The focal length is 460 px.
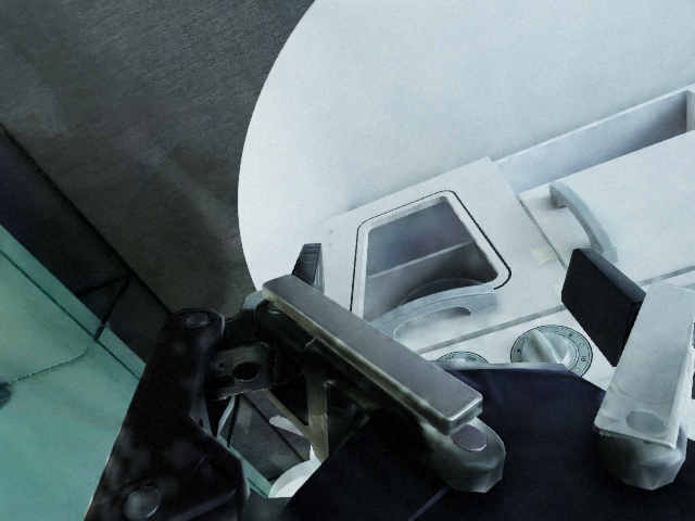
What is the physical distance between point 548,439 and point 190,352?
0.236ft

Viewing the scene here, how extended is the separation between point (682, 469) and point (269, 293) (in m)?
0.083

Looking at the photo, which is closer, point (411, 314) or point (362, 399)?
point (362, 399)

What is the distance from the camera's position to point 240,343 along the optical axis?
0.110m

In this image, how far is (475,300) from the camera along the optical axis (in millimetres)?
408

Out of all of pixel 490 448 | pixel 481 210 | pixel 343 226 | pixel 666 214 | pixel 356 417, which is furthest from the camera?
pixel 343 226

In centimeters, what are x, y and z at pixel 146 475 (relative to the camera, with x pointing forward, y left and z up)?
(7.1, 3.1, -3.3)

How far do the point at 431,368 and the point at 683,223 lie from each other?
17.01 inches

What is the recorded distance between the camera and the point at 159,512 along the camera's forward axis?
0.066 metres

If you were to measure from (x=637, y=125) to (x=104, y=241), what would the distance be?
1.627 metres

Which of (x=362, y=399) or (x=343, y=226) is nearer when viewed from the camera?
(x=362, y=399)

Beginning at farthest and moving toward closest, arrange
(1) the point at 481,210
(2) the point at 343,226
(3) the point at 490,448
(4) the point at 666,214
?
(2) the point at 343,226, (1) the point at 481,210, (4) the point at 666,214, (3) the point at 490,448

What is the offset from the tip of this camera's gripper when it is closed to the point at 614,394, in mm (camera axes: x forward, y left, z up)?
(-94, -10, -26)

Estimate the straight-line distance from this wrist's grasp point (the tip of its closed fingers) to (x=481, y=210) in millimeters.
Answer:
388

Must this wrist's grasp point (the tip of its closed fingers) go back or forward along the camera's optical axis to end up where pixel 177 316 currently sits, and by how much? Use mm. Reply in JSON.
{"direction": "back", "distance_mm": 60}

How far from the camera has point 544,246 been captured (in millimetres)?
445

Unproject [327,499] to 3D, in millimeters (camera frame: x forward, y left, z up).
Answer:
(71, 3, -37)

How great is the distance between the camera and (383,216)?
61.3cm

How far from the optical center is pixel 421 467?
7.6cm

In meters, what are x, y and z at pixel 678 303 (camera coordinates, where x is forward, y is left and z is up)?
(0.100, -0.072, -0.009)

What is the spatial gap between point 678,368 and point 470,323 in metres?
0.337

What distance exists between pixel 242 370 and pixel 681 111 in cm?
67.9

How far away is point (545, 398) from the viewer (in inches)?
3.56

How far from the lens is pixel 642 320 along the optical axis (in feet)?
0.310

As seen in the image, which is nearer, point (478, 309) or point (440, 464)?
point (440, 464)

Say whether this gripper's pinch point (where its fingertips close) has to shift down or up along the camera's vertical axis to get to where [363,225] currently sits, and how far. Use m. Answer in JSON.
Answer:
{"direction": "up", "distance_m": 0.043}

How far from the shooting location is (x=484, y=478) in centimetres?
6.9
